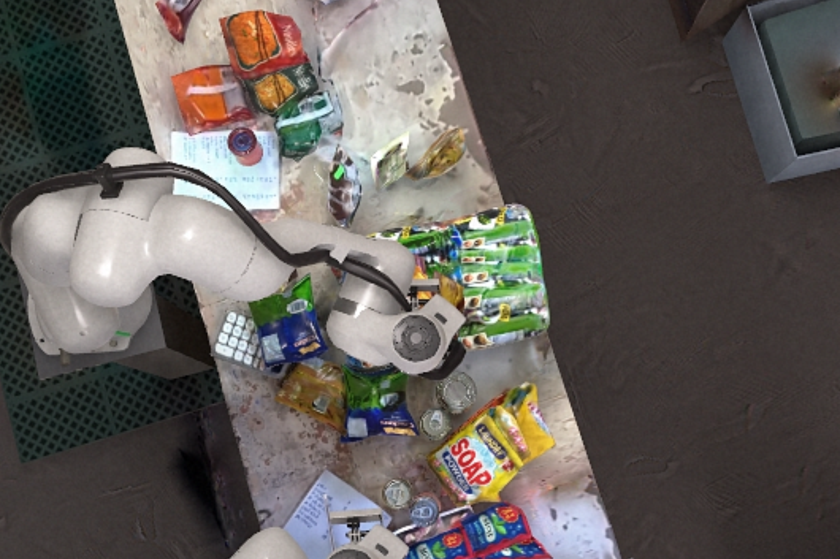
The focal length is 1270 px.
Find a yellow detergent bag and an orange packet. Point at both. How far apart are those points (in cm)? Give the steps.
Yellow detergent bag: pixel (462, 471), depth ~ 220.3 cm
Orange packet: pixel (208, 98), depth ~ 239.5 cm
Offset in the image plane ~ 81.3 cm
Depth offset = 239.5 - 220.3 = 19.2 cm
Straight-line distance = sqrt(offset in the image plane**2 + depth offset**2) = sqrt(81.3**2 + 19.2**2) = 83.5 cm
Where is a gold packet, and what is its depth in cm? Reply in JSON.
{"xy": [316, 377], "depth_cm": 227.1}
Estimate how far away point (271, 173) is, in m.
2.39
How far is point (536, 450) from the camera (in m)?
2.23
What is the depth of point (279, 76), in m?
2.36
